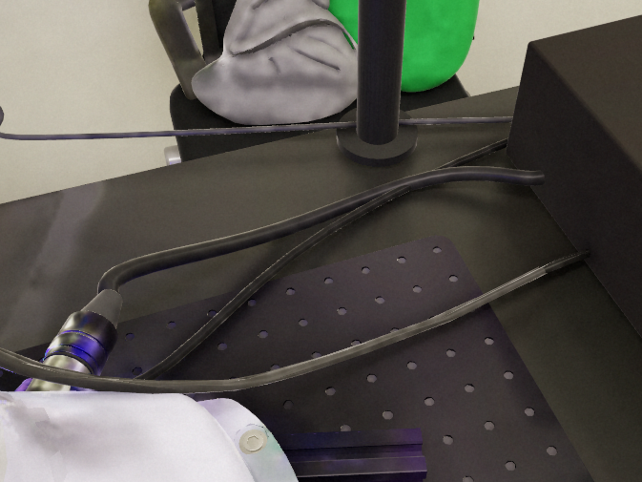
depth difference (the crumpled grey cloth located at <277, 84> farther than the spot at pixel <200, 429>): 79.2 cm
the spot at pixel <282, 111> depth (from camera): 115.9 cm
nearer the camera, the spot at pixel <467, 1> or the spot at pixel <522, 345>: the spot at pixel <522, 345>
